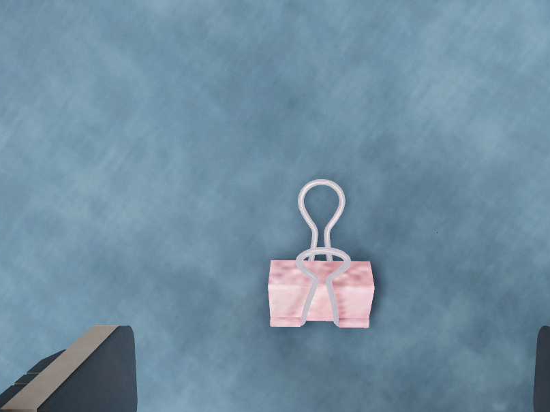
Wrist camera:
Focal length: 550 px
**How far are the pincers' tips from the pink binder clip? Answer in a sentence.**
The pink binder clip sits 4.7 centimetres from the gripper's fingertips.

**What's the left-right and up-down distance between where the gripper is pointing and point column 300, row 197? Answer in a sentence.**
The alignment correction needed for point column 300, row 197 in the gripper's frame is 0.8 centimetres left and 2.9 centimetres up.

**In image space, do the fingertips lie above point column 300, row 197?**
No.

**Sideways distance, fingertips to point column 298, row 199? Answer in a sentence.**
The side offset from the fingertips to point column 298, row 199 works out to 0.8 centimetres left.

